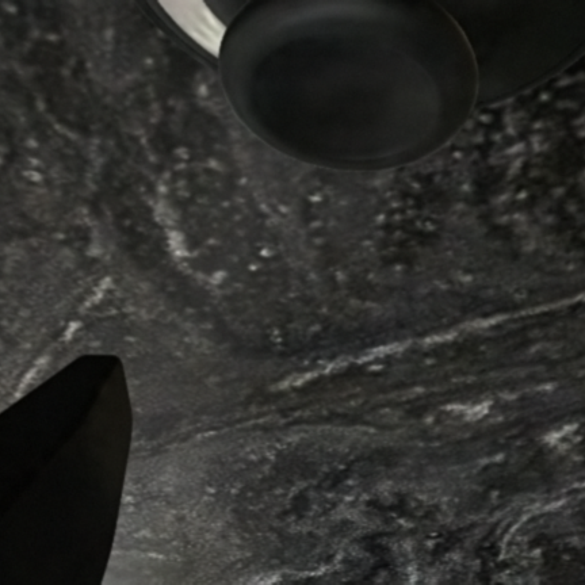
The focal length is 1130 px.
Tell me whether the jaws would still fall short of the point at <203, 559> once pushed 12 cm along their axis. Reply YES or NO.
YES
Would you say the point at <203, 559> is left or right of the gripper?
Left
